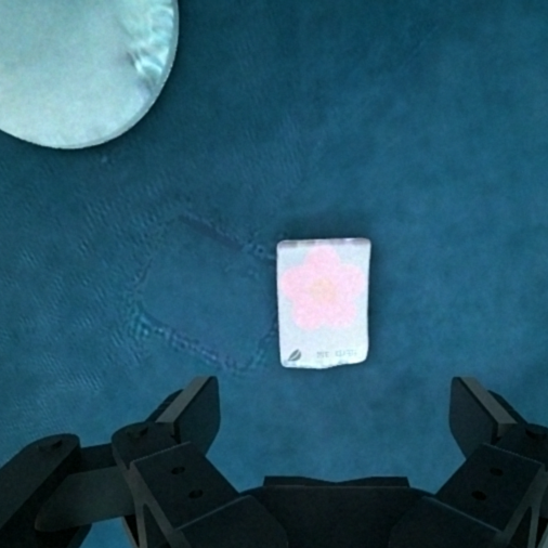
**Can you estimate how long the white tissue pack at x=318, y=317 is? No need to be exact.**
8 centimetres

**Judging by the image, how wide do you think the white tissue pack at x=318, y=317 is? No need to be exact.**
5 centimetres

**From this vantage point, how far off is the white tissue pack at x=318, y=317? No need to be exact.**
24 centimetres

